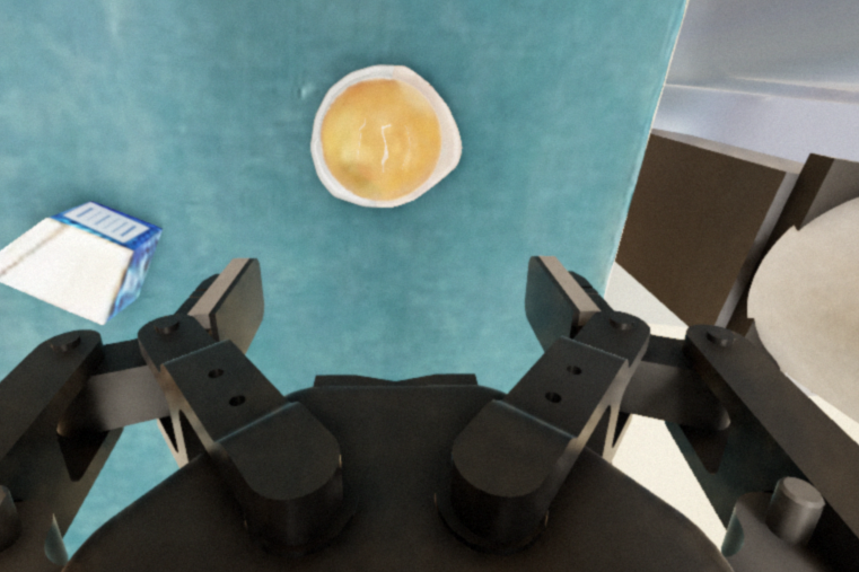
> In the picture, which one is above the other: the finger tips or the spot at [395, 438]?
The finger tips
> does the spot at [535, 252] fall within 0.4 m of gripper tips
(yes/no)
Yes
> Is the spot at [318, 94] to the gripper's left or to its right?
Left
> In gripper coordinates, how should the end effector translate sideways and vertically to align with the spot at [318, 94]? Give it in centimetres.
4.7 cm left / 4.8 cm up
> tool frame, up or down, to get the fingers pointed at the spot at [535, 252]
Down
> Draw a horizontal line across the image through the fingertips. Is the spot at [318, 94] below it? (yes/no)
No
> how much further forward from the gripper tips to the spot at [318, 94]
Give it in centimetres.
16.5 cm
